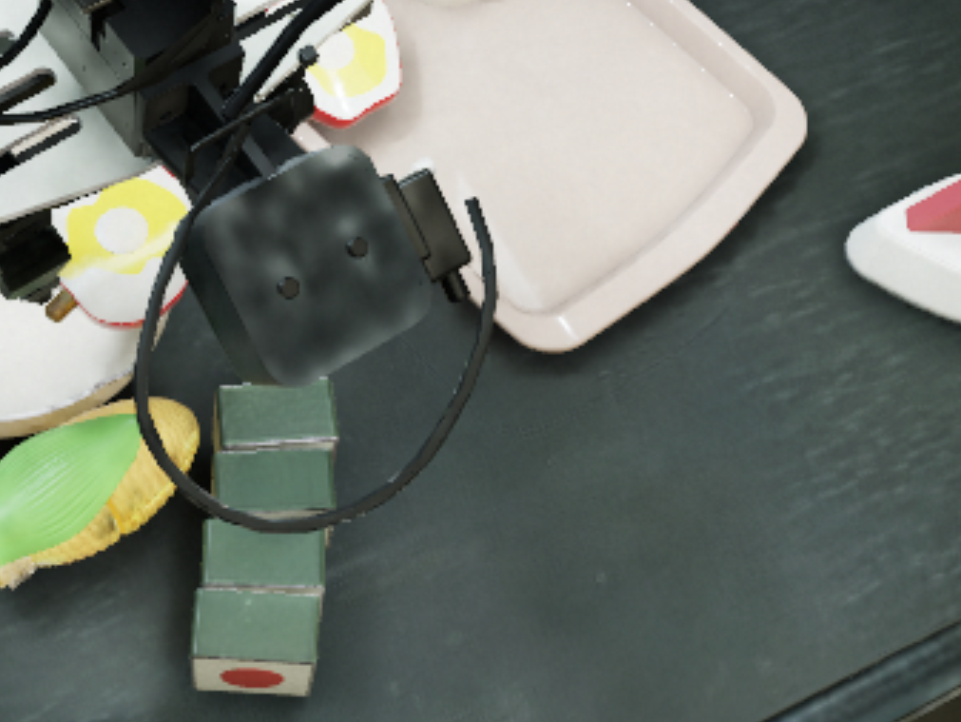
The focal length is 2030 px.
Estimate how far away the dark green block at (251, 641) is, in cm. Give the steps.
True size ≈ 3.7 cm
Opposite edges: (191, 638), (316, 645)
Apparent size = √((316 - 191)² + (645 - 638)²) = 125 px
Depth = focal length · true size / apparent size = 2030 · 3.7 / 125 = 60.1 cm
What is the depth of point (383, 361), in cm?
68.5
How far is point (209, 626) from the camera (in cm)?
59.8
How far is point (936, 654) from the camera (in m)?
0.67
